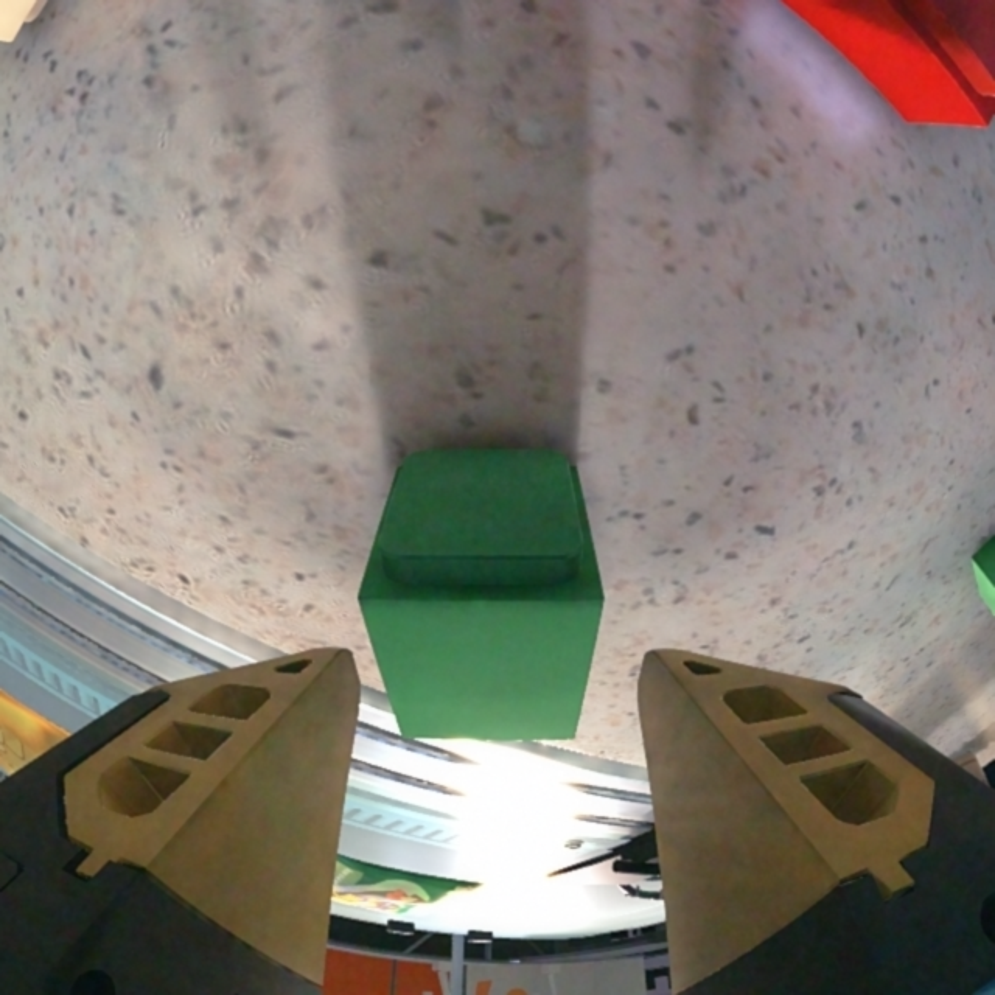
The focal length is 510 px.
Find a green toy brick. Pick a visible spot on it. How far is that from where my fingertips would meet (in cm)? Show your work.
Where the fingertips would meet: pixel (497, 674), depth: about 9.2 cm
Green toy brick: pixel (526, 605), depth: about 6.3 cm
Ahead = object depth - fingertip depth = 6.3 - 9.2 = -2.9 cm
Right of the fingertips: about 0.4 cm
Down from the fingertips: about -2.0 cm
Total distance = sqrt(ahead^2 + right^2 + down^2) = sqrt((-2.9)^2 + 0.4^2 + (-2.0)^2) = 3.5 cm
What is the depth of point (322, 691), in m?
0.074
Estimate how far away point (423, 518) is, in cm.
6.8
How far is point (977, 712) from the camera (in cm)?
17.5
